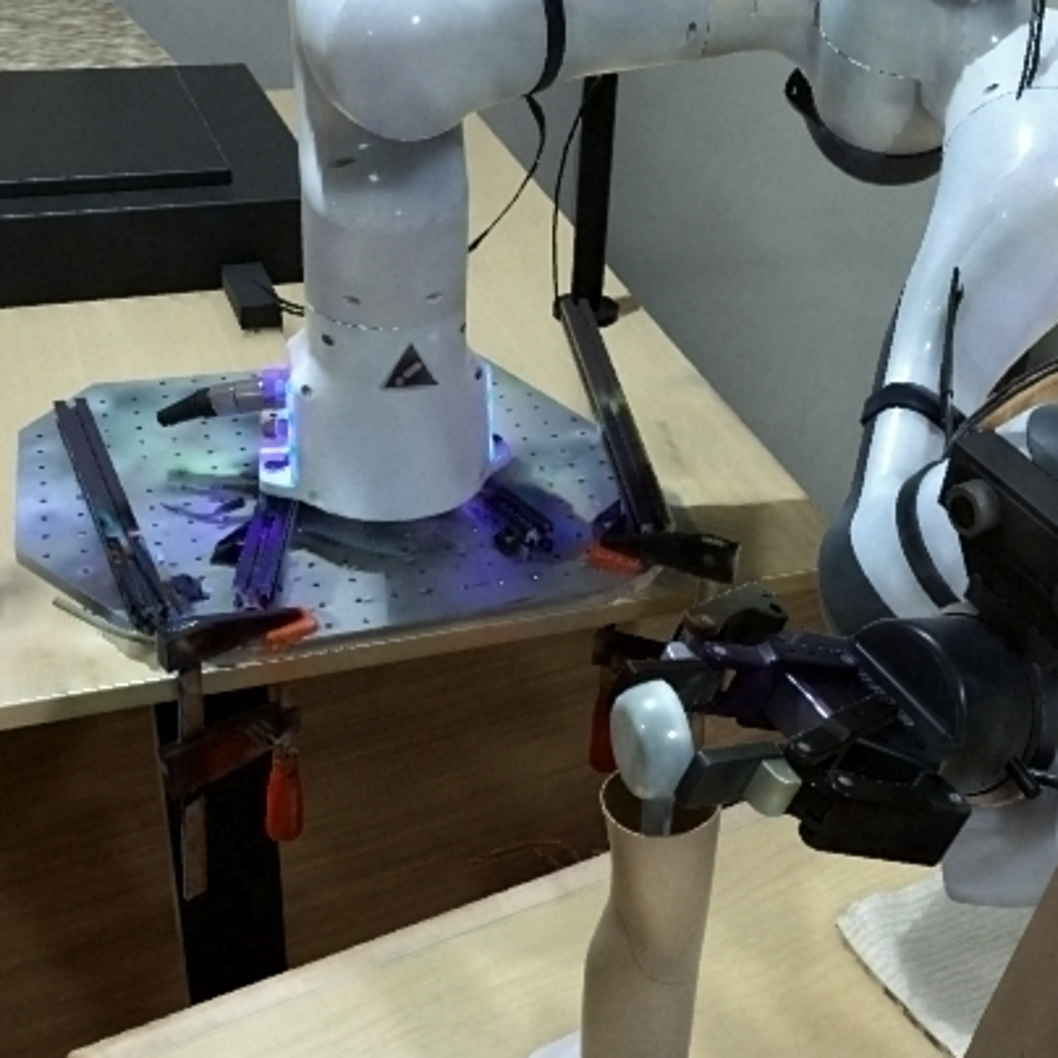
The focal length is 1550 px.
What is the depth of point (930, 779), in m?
0.564
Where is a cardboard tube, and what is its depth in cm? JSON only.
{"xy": [629, 1040], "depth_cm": 59.5}
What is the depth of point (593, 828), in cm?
205.0
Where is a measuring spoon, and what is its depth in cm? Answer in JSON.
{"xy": [648, 747], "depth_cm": 52.1}
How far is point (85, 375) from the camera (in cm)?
133.8
